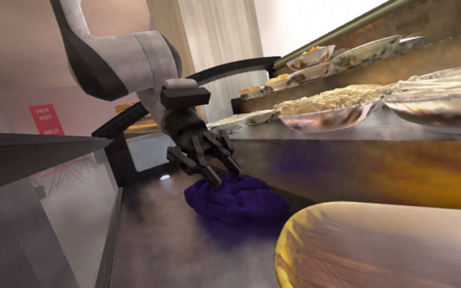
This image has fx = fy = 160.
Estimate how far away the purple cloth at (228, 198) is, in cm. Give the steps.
Actual size ≈ 15.2 cm
Opposite edges: (187, 204), (275, 192)
Size in the image = √((275 − 187)² + (204 − 192)²) = 89 px
Depth = focal length × actual size ÷ size in the image = 160 × 15.2 ÷ 89 = 27.3 cm
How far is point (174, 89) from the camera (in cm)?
29.7
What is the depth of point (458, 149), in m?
0.13
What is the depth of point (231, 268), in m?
0.18
